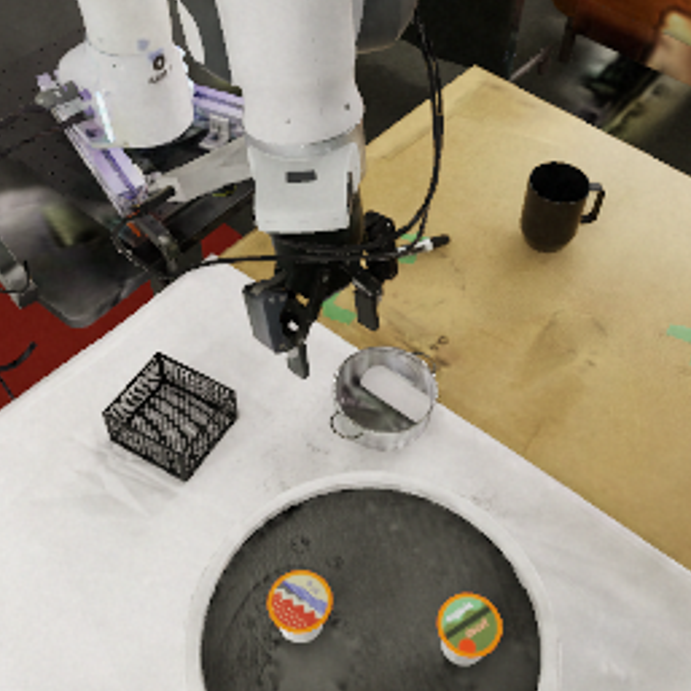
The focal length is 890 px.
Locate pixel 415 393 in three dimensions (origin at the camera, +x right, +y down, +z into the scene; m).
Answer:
(0.085, 0.057, 1.066)

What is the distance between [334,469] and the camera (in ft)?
3.353

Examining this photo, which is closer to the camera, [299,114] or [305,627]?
[299,114]

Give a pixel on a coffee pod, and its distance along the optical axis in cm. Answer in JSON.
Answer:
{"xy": [302, 619], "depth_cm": 69.6}

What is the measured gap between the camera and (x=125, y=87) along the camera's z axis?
3.890 feet

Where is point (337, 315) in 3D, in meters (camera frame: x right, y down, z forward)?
(-0.009, -0.039, 1.159)

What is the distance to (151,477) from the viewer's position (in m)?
1.016

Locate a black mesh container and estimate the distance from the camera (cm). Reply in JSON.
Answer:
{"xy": [186, 469], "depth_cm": 99.2}

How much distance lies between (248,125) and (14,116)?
72.3 cm

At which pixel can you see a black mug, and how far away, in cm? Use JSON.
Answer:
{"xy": [560, 192], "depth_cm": 122.6}

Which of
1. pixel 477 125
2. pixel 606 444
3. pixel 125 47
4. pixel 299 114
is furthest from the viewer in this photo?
pixel 477 125

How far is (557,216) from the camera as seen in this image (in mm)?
1158

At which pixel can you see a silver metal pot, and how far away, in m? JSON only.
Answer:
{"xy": [369, 410], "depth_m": 1.069}

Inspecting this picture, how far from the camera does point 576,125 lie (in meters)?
1.398

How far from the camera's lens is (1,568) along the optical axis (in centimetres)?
95.1

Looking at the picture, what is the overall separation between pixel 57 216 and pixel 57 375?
0.265 m

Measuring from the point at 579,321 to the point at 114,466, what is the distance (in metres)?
0.606

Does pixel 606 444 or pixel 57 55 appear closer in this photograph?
pixel 606 444

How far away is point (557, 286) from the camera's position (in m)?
1.193

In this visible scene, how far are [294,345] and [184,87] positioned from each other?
2.241ft

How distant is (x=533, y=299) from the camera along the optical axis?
1178mm
